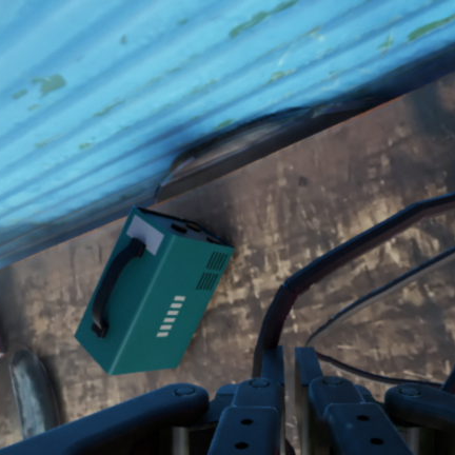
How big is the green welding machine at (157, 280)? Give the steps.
True size ≈ 26.5 cm
Edge pixels: (112, 374), (187, 220)
Apparent size = sqrt((187 - 112)^2 + (374 - 220)^2) = 171 px
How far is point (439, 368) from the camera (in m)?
0.571
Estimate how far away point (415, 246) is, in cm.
61.1
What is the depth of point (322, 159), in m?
0.708
